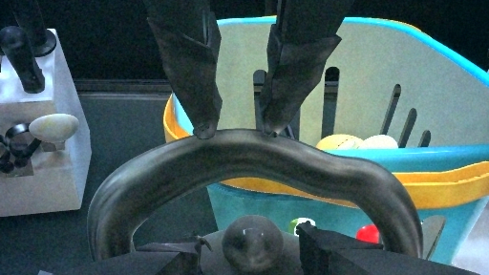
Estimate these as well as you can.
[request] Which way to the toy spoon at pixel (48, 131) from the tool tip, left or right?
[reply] Left
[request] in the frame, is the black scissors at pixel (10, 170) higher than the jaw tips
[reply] Yes
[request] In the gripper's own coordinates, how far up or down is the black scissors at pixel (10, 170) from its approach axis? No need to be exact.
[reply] 2 inches down
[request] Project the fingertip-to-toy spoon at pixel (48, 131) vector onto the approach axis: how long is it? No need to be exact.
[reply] 6 inches
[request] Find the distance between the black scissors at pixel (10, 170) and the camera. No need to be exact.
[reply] 14 inches
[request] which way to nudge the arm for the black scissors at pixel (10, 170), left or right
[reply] Left
